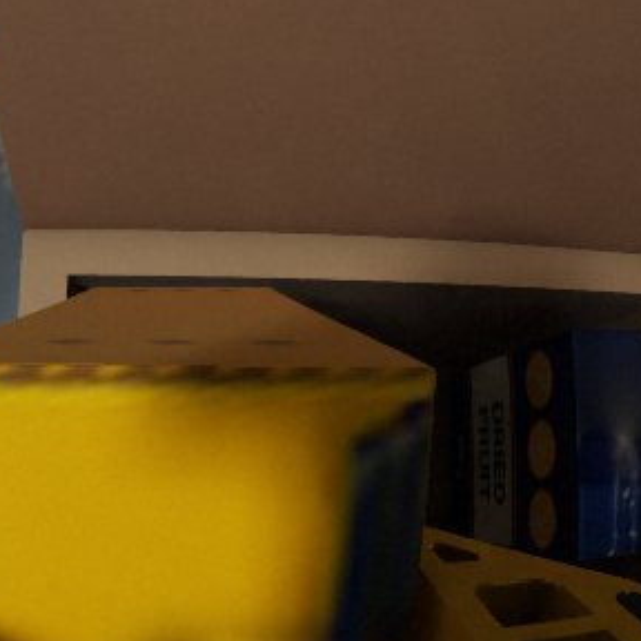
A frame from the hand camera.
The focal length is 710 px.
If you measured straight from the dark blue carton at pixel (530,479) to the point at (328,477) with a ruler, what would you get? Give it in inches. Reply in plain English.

Close to 12.5 inches.

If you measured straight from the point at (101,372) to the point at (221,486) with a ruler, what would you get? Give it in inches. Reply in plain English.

Close to 0.7 inches.

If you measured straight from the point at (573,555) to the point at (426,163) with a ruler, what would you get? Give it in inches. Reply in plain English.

Close to 7.6 inches.

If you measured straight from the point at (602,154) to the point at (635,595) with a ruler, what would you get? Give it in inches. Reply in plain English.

Close to 8.9 inches.

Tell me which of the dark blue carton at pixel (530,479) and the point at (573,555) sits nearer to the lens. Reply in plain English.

The point at (573,555), I think.

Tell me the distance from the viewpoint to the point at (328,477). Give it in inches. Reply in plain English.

The point at (328,477) sits about 2.8 inches away.

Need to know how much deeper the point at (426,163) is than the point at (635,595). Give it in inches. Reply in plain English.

Something like 7.4 inches.

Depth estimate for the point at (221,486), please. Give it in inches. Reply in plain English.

It's 2.8 inches away.

